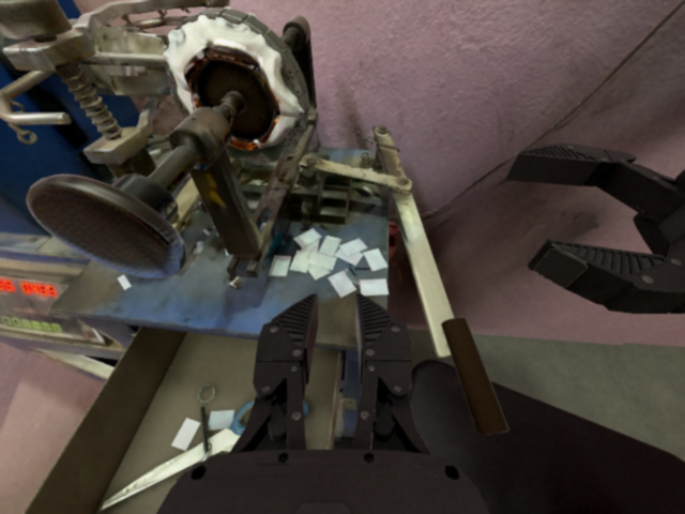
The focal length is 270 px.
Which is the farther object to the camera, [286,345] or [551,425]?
[551,425]

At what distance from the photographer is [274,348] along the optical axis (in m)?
0.15

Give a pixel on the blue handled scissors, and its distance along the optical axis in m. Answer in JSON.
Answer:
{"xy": [153, 474], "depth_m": 0.274}

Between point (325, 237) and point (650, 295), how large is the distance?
0.25m

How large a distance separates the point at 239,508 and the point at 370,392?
0.209 ft

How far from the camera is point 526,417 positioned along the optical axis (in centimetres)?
61.7

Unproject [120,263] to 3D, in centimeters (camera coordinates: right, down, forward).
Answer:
(-9.9, 0.3, 12.2)

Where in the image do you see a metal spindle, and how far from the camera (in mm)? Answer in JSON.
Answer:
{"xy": [88, 218], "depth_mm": 99}

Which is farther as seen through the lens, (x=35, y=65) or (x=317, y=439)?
(x=317, y=439)

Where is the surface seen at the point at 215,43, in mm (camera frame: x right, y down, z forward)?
(-75, -127, 161)

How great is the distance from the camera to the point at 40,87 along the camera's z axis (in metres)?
0.29

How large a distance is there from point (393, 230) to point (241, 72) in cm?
50.7

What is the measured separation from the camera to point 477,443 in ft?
1.92

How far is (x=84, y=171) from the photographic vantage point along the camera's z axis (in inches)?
13.30

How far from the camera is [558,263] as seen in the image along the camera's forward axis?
6.86 inches

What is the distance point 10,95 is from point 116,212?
247mm

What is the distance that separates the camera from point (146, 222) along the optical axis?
97 millimetres

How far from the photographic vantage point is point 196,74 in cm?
18.0

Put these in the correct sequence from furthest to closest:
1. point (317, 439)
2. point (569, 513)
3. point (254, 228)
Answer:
point (569, 513) > point (317, 439) > point (254, 228)
